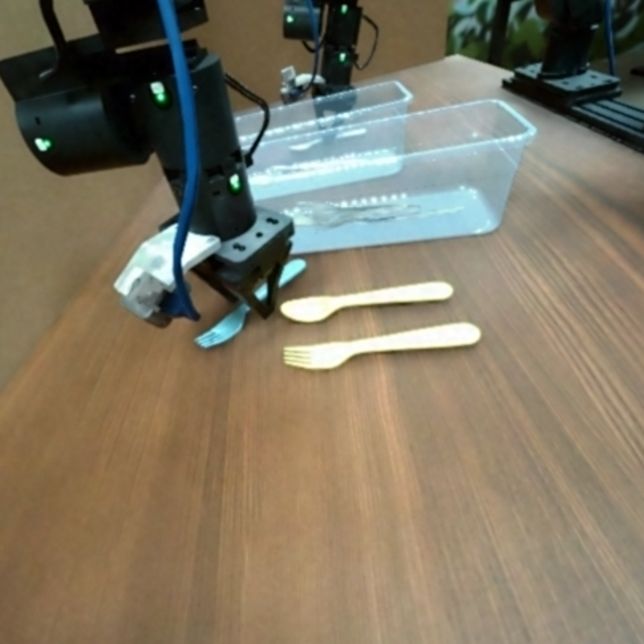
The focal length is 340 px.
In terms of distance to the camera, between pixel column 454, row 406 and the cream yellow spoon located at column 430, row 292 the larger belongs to the cream yellow spoon located at column 430, row 292.
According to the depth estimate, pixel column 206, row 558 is 0.197 metres from the camera.
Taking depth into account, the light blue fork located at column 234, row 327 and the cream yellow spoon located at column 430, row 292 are 0.190 metres apart.
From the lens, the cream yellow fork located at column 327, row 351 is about 0.300 metres away.
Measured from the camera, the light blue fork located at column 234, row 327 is 0.338 metres away.
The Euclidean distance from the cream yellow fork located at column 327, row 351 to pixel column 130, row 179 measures 0.564 metres.
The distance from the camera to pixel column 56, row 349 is 0.356 metres.
